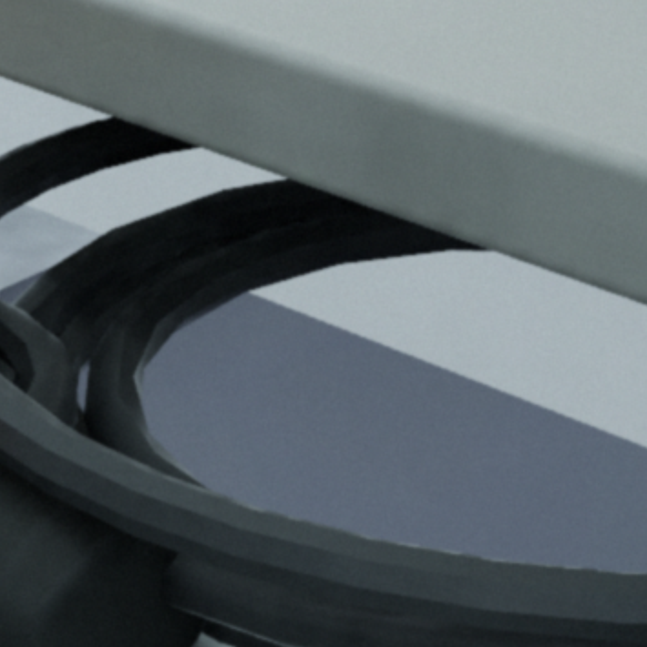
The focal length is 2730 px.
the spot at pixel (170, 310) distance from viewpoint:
454 mm
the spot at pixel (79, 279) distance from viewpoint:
455 mm
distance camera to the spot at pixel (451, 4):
403 mm
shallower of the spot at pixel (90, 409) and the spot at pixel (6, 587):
the spot at pixel (6, 587)
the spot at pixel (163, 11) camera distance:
399 mm
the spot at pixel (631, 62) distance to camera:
382 mm
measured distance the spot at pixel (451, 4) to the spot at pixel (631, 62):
33 mm
